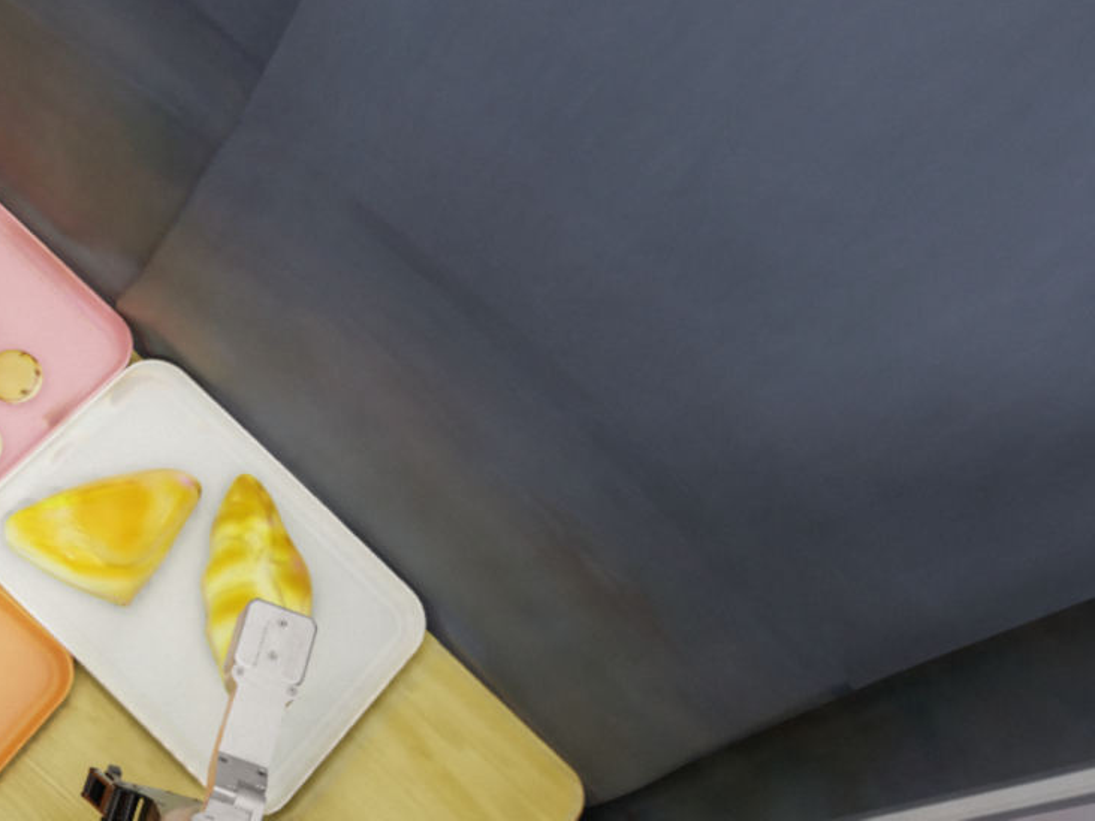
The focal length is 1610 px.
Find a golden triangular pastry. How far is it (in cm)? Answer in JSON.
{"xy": [71, 525], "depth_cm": 112.8}
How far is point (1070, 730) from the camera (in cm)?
85.4
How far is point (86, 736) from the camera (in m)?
1.114
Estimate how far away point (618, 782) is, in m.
1.177
